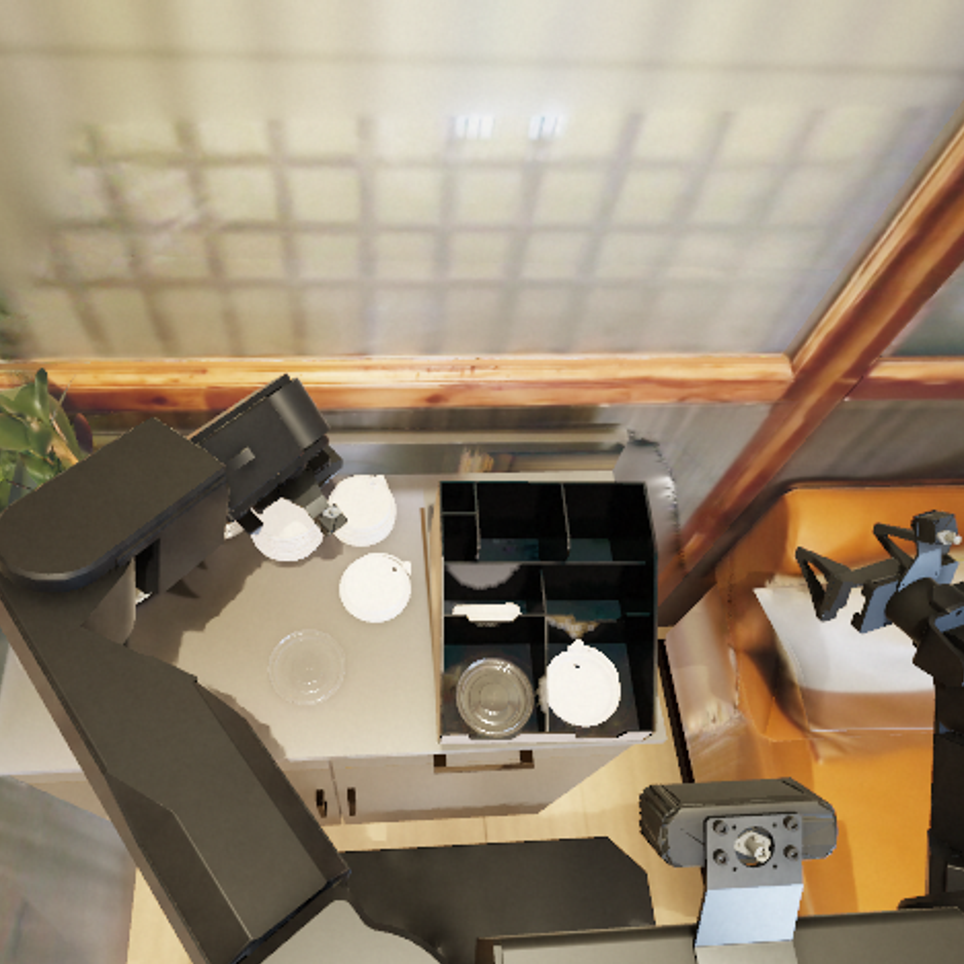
> Across, is the white lid at (371, 592) bigger than 6 cm? Write 1 for yes and 0 for no.
1
> In this image, which is closer: the cabinet at (449, 798) or the white lid at (371, 592)?
The white lid.
> Depth to the black organizer at (609, 558), please. Use cm.
106.5 cm.
